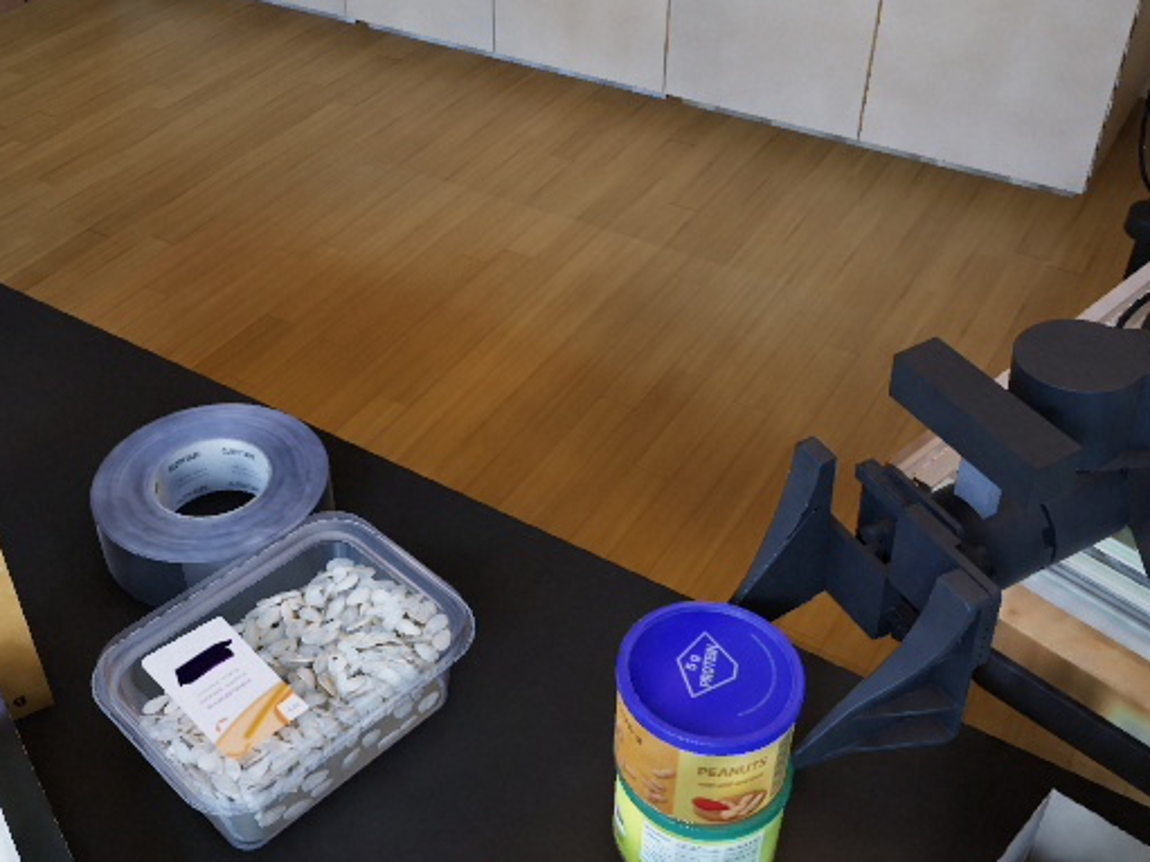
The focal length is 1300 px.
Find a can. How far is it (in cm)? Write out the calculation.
Position in the image: (683, 788)
Edges: (614, 750), (782, 781)
Span in pixels = √((782 − 614)² + (781 − 750)²) = 171 px
Physical span ≈ 8.0 cm
Distance = focal length × physical span / span in pixels = 1300 × 8.0 / 171 = 60.8 cm
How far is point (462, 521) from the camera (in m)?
0.875
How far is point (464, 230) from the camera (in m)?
2.569
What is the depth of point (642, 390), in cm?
215.2
